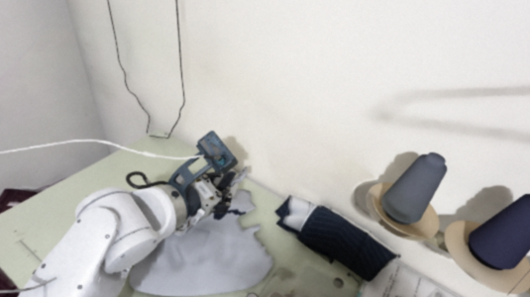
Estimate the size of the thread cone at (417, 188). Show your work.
Physical span ≈ 13.5 cm
Edge pixels: (390, 219), (444, 160)
Apparent span = √((444 − 390)² + (219 − 160)²) = 80 px
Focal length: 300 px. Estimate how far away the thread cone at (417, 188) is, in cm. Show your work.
Distance = focal length × physical span / apparent span = 300 × 13.5 / 80 = 50.6 cm
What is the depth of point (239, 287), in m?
0.66
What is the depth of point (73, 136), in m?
1.25
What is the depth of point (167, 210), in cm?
44.6
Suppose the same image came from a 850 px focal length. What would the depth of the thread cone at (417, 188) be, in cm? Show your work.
Distance = focal length × physical span / apparent span = 850 × 13.5 / 80 = 143.4 cm
